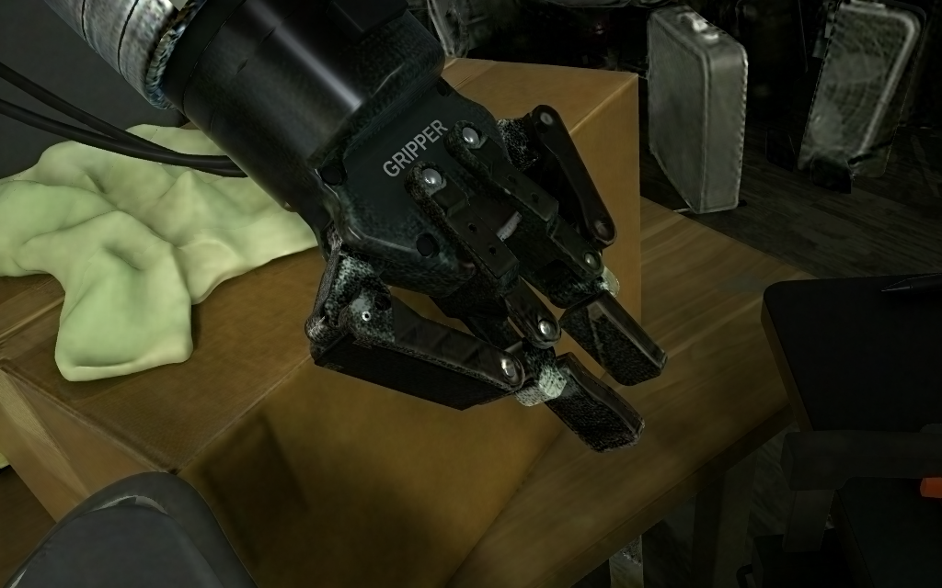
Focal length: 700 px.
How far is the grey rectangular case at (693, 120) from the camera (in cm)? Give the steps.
Actual size ≈ 61.2 cm
Opposite edges: (692, 213), (695, 11)
Size in the image = √((695 − 692)² + (213 − 11)²) = 202 px
Distance = focal length × actual size ÷ size in the image = 700 × 61.2 ÷ 202 = 212.1 cm
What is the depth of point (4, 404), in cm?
42.6
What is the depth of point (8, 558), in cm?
59.4
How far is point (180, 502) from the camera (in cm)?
18.5
